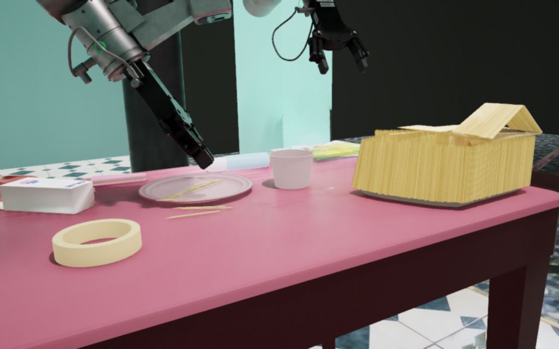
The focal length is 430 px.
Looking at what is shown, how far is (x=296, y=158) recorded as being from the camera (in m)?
0.589

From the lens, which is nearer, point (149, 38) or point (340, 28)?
point (149, 38)

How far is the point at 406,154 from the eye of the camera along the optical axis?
51.5 centimetres

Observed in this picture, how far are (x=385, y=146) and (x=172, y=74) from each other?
1.789 feet

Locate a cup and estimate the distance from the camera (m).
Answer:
(294, 166), 0.592 m

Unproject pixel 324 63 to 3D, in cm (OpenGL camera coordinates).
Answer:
(7.4, 18.3, -71.1)

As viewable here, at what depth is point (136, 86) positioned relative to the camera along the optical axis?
0.478 metres

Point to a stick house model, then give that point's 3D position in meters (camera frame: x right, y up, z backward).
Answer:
(416, 168), at (0.162, 0.007, -0.509)

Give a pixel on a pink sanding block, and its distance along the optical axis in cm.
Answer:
[102, 180], 64.9 cm

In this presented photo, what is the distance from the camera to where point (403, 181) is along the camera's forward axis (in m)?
0.520

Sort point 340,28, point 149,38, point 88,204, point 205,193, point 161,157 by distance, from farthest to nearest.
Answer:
point 161,157 → point 340,28 → point 205,193 → point 88,204 → point 149,38

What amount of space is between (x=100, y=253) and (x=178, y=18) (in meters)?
0.282

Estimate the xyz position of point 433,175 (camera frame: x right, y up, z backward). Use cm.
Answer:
(17.8, -0.1, -49.8)

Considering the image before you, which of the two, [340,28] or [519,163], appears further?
[340,28]

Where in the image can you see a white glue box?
(21, 199)

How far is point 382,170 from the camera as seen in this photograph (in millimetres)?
533

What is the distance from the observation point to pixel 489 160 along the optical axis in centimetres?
50.3

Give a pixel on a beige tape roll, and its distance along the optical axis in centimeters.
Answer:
(127, 243), 38.6 centimeters

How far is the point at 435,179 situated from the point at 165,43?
0.626m

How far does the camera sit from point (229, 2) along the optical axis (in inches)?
19.56

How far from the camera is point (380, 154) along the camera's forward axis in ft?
1.745

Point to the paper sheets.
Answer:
(328, 150)

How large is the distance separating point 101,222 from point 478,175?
1.361 feet
